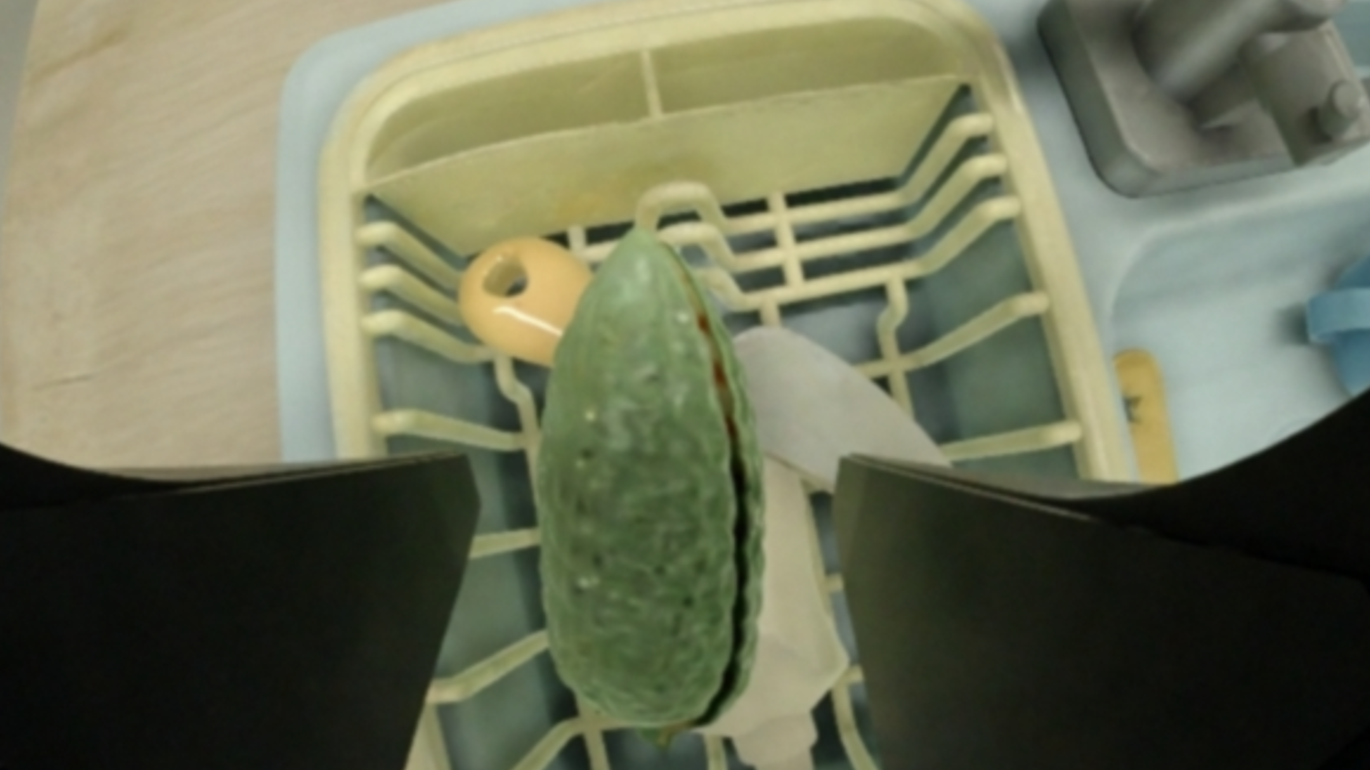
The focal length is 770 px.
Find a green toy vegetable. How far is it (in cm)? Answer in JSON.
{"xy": [615, 423], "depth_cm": 12.2}
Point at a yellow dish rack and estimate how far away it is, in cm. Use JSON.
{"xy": [516, 116], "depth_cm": 16.2}
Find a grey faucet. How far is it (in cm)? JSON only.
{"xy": [1210, 48], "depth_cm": 11.4}
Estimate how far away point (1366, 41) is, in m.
0.189
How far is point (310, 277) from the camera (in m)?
0.144
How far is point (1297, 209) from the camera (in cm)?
14.7
